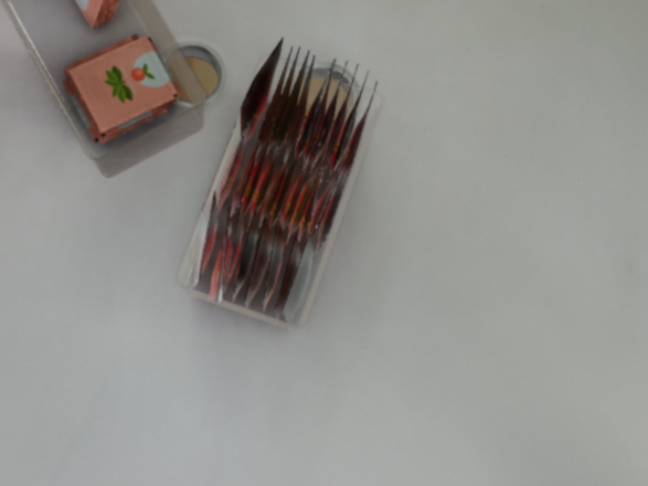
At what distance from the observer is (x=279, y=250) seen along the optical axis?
694 millimetres

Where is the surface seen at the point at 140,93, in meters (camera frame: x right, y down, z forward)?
(-0.160, -0.131, 0.740)

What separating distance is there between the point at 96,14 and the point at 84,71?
6.1 cm

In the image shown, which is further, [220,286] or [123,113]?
[123,113]

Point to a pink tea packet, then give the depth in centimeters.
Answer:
(136,76), 74.2 centimeters

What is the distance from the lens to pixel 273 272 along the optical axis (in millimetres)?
679

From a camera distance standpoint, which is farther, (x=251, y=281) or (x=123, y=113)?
(x=123, y=113)

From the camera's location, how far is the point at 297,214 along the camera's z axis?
69.6 centimetres

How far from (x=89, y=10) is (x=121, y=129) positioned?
0.395ft

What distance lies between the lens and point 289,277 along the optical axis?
0.68 m

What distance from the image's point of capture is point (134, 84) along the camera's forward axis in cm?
74.0

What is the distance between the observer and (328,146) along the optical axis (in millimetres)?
723

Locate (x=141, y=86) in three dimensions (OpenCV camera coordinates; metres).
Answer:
(-0.160, -0.137, 0.741)

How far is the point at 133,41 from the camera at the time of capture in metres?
0.75

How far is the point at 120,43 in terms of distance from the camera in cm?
75.5

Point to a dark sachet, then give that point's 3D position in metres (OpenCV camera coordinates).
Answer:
(262,92), at (-0.053, -0.128, 0.719)

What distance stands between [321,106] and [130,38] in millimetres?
202

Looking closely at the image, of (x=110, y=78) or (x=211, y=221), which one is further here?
(x=110, y=78)

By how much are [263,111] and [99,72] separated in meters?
0.15
